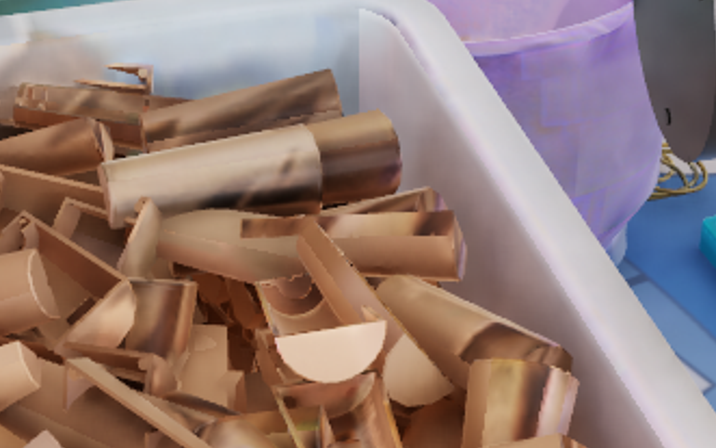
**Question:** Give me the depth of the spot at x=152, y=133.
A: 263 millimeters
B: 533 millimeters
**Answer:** B

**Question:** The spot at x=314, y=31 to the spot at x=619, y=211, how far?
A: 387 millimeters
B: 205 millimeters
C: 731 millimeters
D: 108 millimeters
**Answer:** D

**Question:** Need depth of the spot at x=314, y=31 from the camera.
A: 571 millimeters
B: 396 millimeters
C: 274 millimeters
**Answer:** A

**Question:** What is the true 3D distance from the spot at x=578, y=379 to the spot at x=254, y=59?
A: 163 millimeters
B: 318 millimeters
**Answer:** A

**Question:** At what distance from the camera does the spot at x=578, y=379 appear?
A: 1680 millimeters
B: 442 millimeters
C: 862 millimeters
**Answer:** B

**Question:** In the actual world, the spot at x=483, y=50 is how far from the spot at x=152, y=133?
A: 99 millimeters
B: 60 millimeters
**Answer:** A

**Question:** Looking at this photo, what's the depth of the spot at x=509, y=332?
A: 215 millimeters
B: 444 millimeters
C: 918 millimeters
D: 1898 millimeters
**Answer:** B

